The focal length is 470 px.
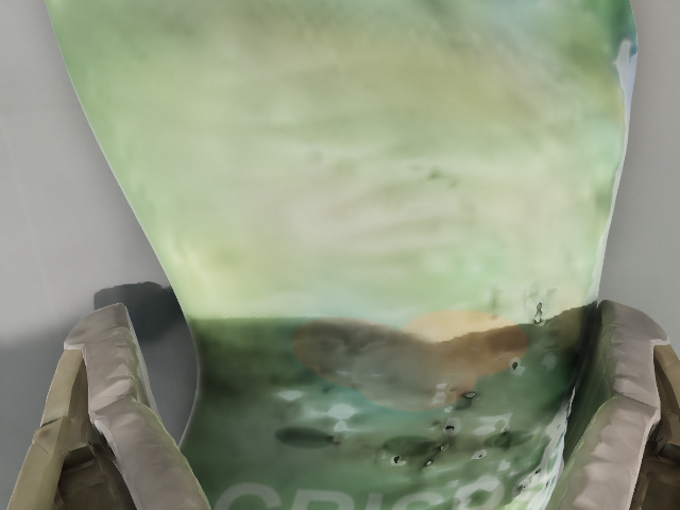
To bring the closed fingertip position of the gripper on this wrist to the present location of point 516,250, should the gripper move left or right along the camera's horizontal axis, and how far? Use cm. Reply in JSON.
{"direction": "right", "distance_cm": 3.4}

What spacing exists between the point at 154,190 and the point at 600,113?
10.6 centimetres

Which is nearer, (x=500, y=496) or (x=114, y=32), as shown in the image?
(x=114, y=32)

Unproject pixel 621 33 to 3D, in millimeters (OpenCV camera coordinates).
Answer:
(71, -56, 118)

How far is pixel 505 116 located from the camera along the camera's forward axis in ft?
0.35

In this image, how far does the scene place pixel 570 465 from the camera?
0.08 m

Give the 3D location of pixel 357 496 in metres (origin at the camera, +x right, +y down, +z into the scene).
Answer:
(0.005, 0.062, 0.121)

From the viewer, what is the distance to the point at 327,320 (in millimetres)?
109

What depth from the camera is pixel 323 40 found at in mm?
104

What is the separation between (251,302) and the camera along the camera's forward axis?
108 millimetres

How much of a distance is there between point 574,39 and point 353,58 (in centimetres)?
5.6

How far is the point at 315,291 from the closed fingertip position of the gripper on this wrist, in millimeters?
37

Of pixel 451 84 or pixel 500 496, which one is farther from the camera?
pixel 500 496

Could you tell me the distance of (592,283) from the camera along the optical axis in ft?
0.40

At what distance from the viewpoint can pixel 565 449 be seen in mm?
117

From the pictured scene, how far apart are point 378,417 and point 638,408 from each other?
5.5cm

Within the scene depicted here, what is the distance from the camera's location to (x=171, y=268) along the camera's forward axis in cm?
11.0

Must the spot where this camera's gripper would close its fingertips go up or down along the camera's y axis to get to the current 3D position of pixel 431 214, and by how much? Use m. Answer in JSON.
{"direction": "up", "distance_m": 0.023}

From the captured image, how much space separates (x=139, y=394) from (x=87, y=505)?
20mm

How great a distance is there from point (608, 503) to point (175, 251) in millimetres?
94

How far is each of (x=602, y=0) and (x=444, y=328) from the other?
0.09 metres

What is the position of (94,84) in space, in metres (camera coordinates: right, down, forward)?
(-0.051, -0.036, 0.098)

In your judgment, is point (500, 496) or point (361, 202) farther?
point (500, 496)

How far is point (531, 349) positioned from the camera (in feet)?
0.38

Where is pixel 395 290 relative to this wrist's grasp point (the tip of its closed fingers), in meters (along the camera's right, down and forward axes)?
(0.006, -0.006, -0.034)
